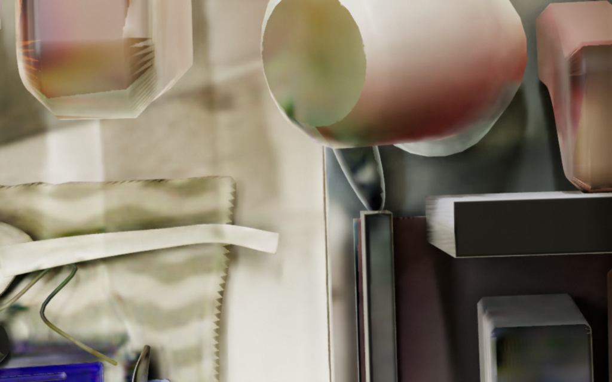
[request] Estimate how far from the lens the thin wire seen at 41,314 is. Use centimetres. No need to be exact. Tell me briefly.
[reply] About 66 cm.
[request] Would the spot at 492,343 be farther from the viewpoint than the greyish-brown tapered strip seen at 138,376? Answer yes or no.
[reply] No.
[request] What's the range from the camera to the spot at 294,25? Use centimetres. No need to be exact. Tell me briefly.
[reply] Roughly 51 cm from the viewpoint.
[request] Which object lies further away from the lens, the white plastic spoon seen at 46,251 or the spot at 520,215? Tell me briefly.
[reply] The white plastic spoon seen at 46,251 is more distant.
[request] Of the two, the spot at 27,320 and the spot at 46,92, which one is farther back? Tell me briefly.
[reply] My answer is the spot at 27,320.
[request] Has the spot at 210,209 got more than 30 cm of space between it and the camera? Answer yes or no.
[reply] Yes.
